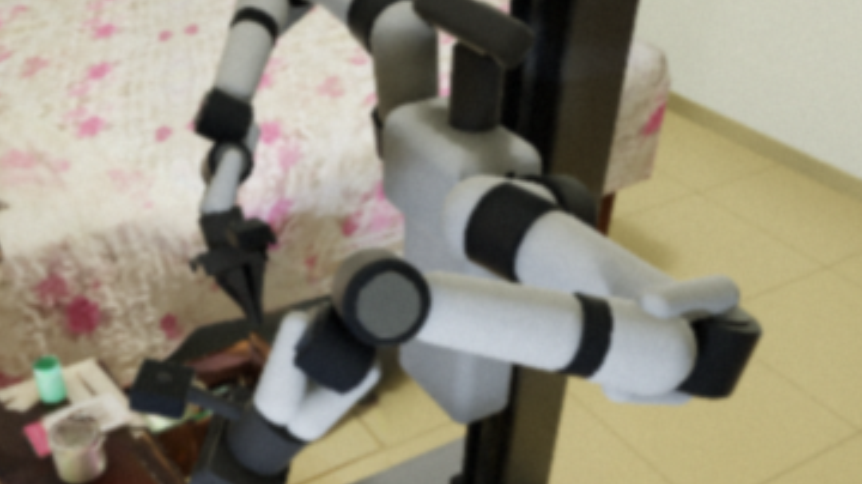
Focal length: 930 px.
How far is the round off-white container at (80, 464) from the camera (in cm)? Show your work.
Actual size ≈ 4.8 cm
Opposite edges: (57, 471), (105, 458)
Apparent size = √((105 − 57)² + (471 − 458)²) = 50 px
Distance from the camera = focal length × actual size / apparent size = 930 × 4.8 / 50 = 89.3 cm
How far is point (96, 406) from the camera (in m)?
1.05
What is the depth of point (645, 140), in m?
2.18
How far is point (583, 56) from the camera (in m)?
1.05
